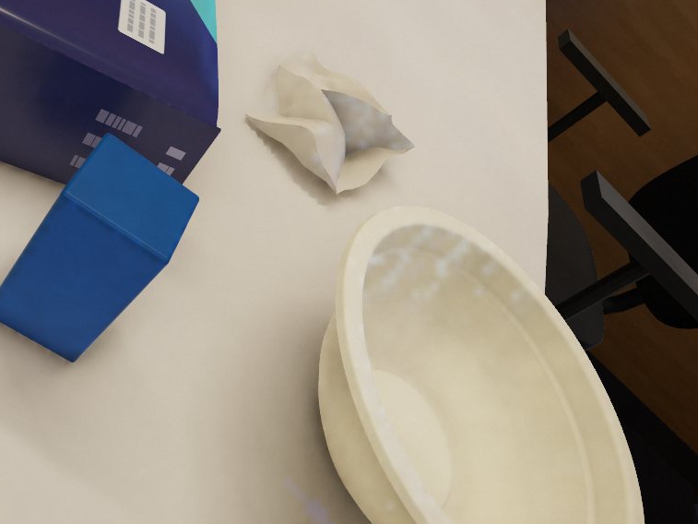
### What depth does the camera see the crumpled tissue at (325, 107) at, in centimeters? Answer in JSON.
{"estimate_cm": 33.5}

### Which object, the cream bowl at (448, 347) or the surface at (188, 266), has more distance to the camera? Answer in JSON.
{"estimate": "cream bowl at (448, 347)"}

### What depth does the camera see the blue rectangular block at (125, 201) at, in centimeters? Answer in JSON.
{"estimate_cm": 15.3}

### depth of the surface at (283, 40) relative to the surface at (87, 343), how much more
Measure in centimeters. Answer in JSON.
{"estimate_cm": 21.3}

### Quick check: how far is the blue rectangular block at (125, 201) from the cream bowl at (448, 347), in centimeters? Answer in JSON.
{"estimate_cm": 18.4}

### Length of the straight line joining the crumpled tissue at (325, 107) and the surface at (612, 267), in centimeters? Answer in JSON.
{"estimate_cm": 176.5}

